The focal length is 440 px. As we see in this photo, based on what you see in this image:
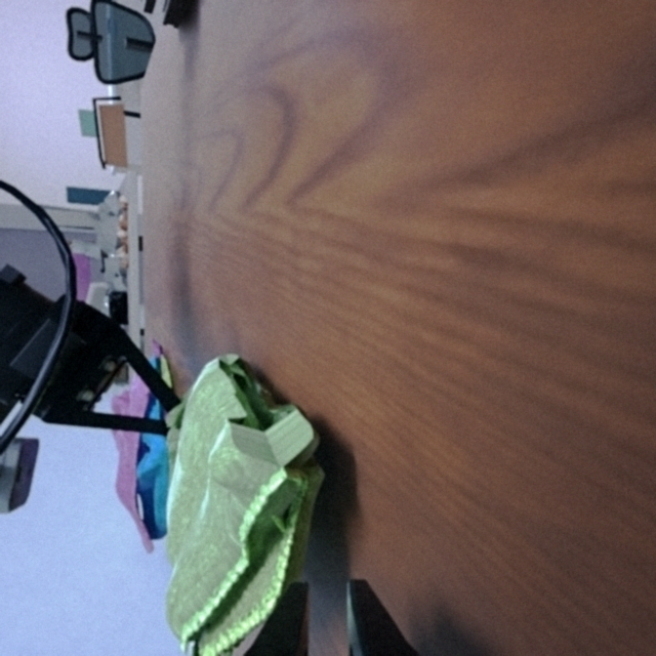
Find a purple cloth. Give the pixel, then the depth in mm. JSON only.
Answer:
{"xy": [123, 485], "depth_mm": 620}

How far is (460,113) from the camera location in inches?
4.87

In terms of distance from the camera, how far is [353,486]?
185 millimetres

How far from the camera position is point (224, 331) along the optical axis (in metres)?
0.370

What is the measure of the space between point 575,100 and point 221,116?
321mm

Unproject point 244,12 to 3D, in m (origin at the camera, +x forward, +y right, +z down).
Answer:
(0.296, -0.056, -0.210)

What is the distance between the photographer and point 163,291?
28.69 inches

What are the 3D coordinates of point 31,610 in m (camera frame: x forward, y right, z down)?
(0.593, -0.396, 0.377)

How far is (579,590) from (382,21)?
0.178m

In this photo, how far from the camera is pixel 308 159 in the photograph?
214 millimetres

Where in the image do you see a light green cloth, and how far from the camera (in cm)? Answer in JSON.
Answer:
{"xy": [229, 525], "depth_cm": 17.2}

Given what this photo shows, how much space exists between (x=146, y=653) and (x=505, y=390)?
25.10 inches

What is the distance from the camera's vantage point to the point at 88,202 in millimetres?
1527

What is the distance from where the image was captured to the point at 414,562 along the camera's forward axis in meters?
0.149

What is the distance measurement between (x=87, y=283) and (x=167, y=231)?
1.077 meters

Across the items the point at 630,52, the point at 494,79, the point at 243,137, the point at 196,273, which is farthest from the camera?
the point at 196,273

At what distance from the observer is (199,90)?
0.431 meters

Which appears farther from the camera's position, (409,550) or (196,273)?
(196,273)
